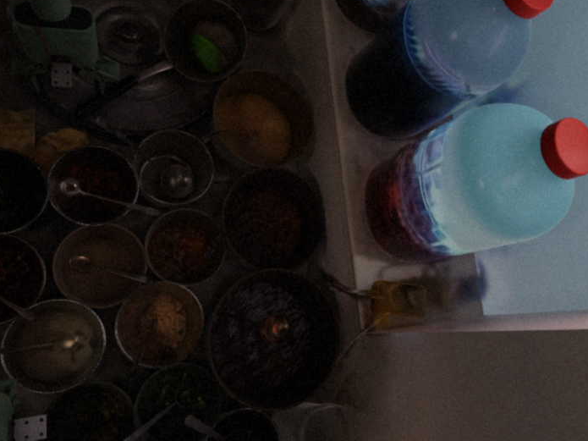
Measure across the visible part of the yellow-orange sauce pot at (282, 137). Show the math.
Actual size ~ 19.5 cm
Edges: (210, 126), (310, 110)
Apparent size = sqrt((310 - 210)**2 + (126 - 110)**2) = 101 px
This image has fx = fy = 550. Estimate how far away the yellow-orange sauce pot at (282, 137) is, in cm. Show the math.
Distance = focal length * actual size / apparent size = 550 * 19.5 / 101 = 106.2 cm
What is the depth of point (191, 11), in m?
1.02
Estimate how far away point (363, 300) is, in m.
0.95
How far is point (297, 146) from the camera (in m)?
1.11
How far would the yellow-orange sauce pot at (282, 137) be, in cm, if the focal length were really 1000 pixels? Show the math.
Distance = focal length * actual size / apparent size = 1000 * 19.5 / 101 = 193.1 cm
